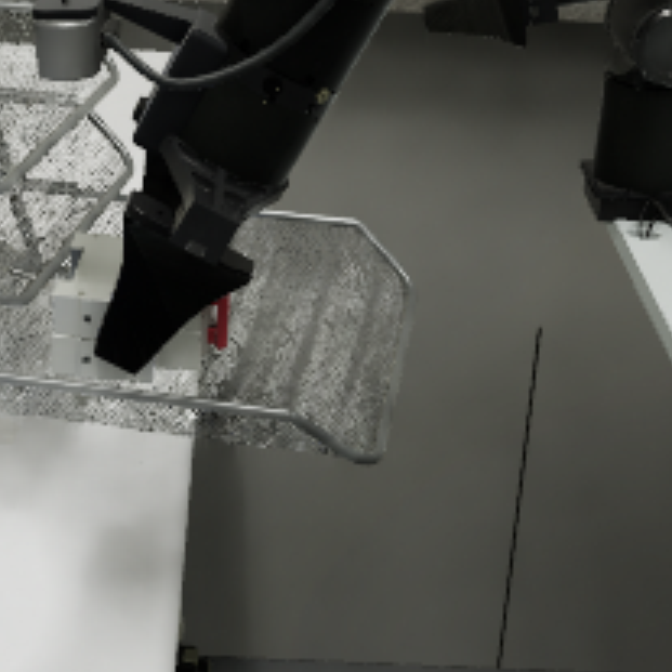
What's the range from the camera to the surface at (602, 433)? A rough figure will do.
1.9 metres.
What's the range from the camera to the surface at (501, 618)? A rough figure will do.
2.0 metres.
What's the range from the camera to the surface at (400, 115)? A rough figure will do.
1.7 metres.
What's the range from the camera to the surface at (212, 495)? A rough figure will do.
1.9 metres.
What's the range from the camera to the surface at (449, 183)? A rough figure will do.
1.8 metres.
